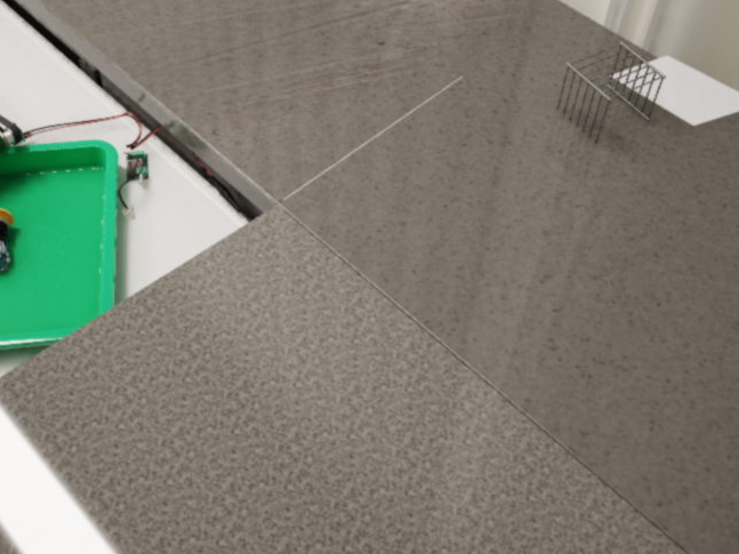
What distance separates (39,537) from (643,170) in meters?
0.767

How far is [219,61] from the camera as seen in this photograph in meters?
1.191

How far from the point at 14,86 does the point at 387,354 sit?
0.736m

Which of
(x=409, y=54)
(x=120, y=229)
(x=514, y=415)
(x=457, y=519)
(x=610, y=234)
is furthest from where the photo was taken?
(x=409, y=54)

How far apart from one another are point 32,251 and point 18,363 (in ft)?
0.526

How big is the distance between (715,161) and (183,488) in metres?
0.728

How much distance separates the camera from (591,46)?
124.0 cm

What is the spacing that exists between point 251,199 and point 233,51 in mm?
245

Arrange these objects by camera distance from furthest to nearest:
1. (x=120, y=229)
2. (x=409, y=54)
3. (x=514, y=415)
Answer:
(x=409, y=54), (x=120, y=229), (x=514, y=415)

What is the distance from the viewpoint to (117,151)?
3.974ft

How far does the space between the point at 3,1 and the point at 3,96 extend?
283 mm

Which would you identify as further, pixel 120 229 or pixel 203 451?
pixel 120 229

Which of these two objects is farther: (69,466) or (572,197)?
(572,197)

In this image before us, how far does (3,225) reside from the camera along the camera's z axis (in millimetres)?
1083

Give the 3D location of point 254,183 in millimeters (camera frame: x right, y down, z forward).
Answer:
(-133, -108, 1052)

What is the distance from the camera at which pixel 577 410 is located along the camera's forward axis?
877 mm

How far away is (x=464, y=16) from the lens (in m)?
1.273

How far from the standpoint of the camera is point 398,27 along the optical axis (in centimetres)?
125.0

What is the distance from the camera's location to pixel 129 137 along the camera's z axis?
122.9 centimetres

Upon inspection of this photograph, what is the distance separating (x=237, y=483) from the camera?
0.814m

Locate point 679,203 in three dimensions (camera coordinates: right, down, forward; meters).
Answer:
(0.355, -0.084, 1.057)

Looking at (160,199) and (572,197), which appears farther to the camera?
(160,199)

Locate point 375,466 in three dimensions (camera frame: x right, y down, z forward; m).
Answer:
(0.005, 0.172, 0.831)
